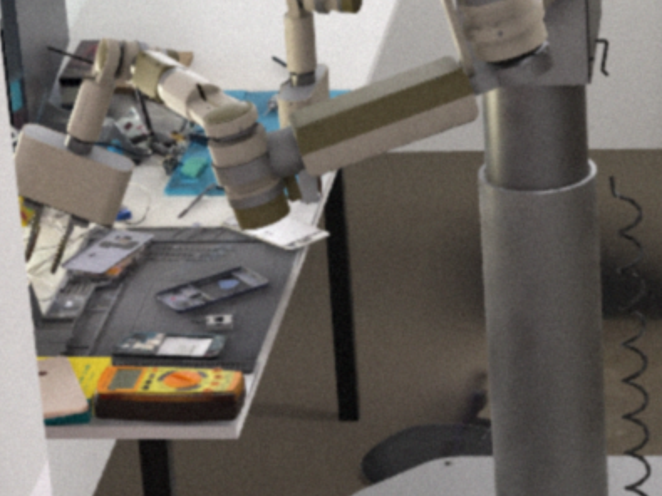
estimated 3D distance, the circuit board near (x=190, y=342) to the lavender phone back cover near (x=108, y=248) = 33 cm
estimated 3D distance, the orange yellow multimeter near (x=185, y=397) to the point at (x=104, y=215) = 33 cm
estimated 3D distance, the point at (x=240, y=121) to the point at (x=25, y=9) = 106 cm
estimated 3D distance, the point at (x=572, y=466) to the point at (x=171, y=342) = 59 cm
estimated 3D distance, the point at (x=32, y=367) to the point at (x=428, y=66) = 69 cm
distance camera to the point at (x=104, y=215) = 409 cm
